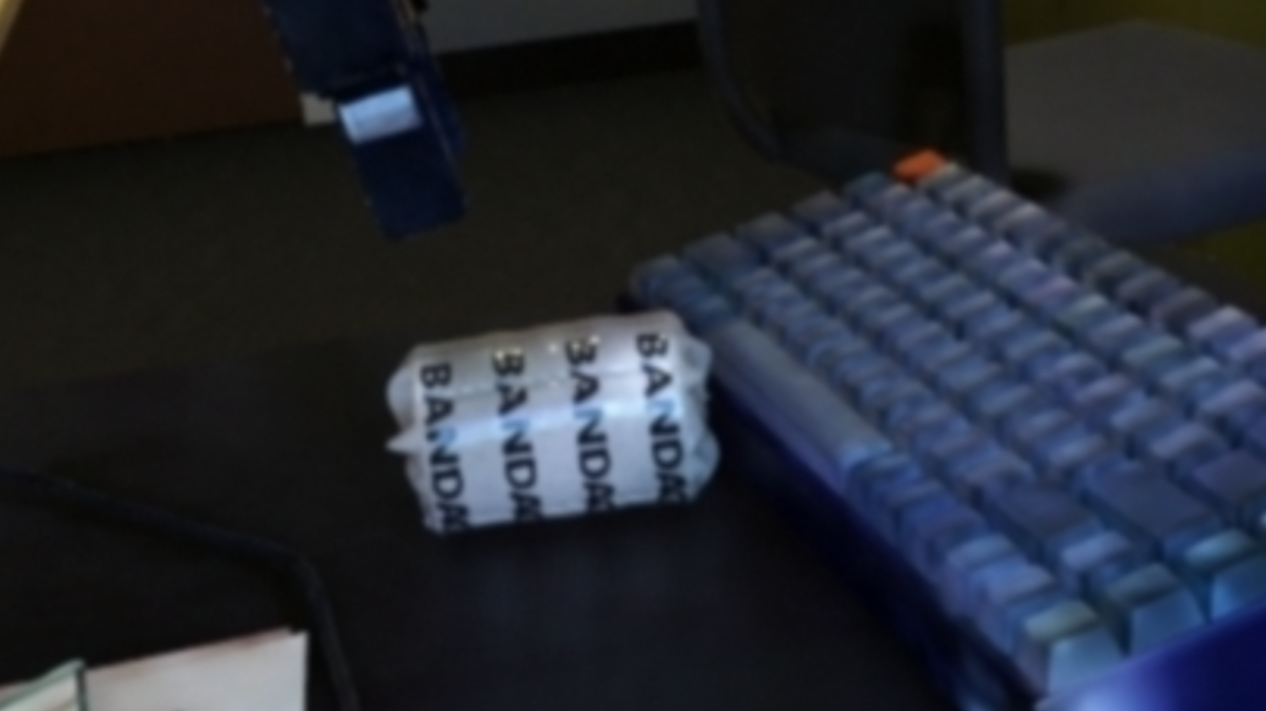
From end to end, how long is the white cylinder at pixel (656, 446)?
84 mm
The white cylinder at pixel (656, 446): how wide?
52 mm
Which one is more in the foreground, the keyboard at pixel (1041, 546) or the white cylinder at pixel (656, 446)?
The keyboard
